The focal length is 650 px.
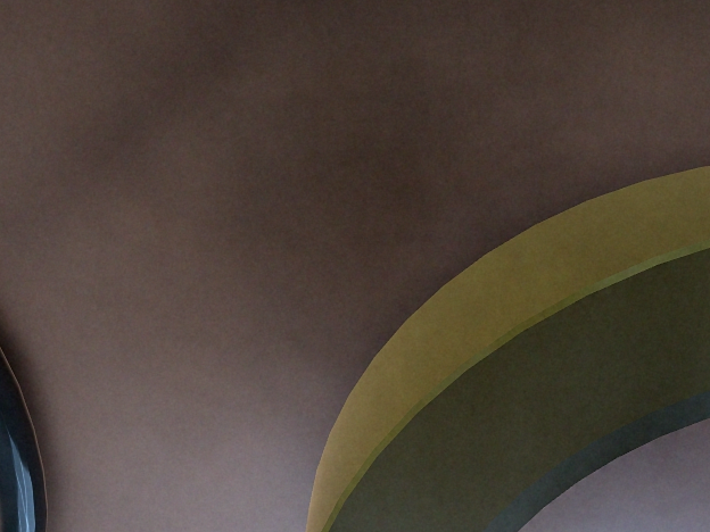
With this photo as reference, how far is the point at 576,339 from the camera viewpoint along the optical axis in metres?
0.056

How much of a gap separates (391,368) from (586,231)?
0.96 inches

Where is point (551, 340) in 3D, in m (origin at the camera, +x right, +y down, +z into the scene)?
(0.017, 0.006, 0.056)

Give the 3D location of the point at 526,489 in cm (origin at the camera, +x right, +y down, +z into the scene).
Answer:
(1.6, 2.1, 6.1)

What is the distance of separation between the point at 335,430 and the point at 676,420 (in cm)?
3.8

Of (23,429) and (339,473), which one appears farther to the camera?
(23,429)

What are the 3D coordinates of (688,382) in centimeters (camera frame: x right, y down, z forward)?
(2.9, 1.0, 5.7)

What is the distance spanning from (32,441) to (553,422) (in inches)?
3.39

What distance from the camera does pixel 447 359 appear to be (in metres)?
0.060

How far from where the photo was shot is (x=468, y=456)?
0.197 feet

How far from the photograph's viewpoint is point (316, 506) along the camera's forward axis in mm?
73

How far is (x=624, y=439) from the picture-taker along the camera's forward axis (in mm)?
59

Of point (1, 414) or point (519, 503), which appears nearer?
point (519, 503)

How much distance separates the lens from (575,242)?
0.063 meters

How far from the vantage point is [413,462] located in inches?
2.39

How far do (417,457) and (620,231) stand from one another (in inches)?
1.11

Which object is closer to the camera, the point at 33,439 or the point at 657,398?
the point at 657,398

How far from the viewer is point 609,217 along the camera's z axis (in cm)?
6.4

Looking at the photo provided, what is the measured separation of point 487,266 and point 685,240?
2.1cm

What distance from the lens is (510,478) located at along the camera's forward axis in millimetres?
61
